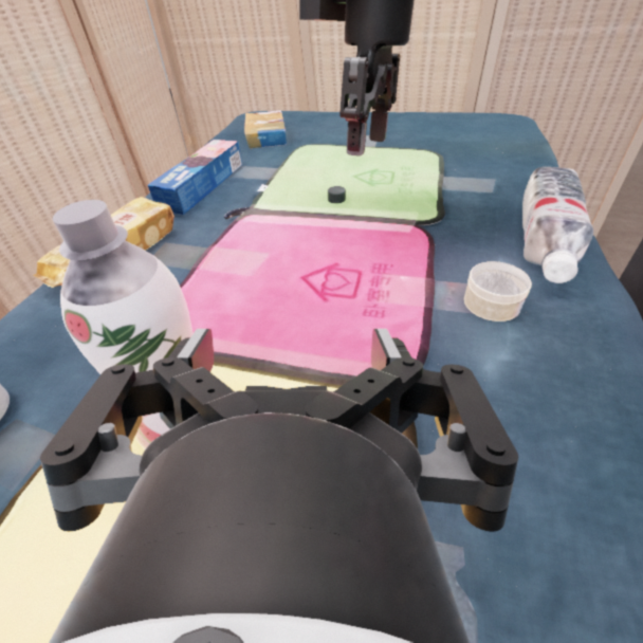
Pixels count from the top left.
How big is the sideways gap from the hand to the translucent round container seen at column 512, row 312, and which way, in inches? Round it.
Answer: 9in right
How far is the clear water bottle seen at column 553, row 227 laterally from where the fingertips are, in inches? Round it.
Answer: 11in right
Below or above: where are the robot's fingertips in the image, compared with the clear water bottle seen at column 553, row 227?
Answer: below
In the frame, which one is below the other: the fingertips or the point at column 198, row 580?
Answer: the point at column 198, row 580
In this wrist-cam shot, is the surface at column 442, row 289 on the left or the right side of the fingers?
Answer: right
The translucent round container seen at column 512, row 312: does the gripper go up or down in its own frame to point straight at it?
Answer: down
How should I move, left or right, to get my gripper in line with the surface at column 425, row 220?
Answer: right
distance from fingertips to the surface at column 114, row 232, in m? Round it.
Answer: 0.11m
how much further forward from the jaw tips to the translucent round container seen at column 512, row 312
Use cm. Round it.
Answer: 18cm
